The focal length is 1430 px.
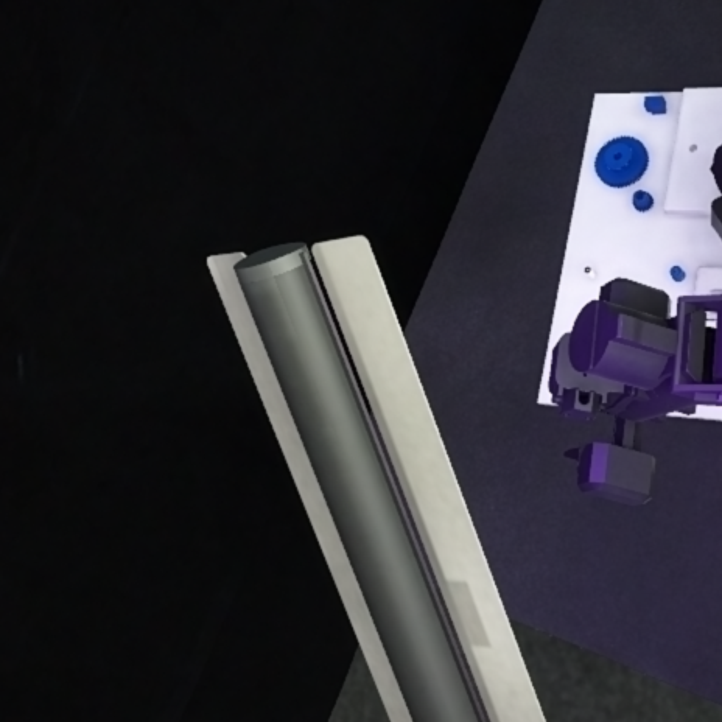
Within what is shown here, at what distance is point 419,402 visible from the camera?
732mm

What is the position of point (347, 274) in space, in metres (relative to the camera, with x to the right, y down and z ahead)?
(-0.007, -0.044, 0.726)

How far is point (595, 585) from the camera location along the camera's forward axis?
4.934ft

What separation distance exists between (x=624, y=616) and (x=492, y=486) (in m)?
0.21

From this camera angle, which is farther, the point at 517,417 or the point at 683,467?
the point at 517,417

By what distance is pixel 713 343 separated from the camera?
1094mm

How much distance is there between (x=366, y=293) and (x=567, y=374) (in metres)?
0.46

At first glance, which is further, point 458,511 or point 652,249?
point 652,249

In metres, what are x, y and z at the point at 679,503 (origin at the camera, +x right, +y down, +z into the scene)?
(0.333, 0.149, 1.490)

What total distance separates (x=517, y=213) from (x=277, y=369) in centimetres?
97.4

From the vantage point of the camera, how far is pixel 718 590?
144.3 centimetres

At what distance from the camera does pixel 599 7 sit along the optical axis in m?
1.73

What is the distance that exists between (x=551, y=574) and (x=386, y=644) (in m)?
0.76

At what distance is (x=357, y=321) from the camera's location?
736 mm

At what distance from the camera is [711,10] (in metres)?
1.65

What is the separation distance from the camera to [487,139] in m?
1.74

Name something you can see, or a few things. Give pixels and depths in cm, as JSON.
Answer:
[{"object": "long dark grey cylinder", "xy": [332, 475], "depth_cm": 76.7}, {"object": "large blue disc", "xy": [621, 153], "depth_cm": 161.8}]

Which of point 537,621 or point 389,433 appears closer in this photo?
point 389,433
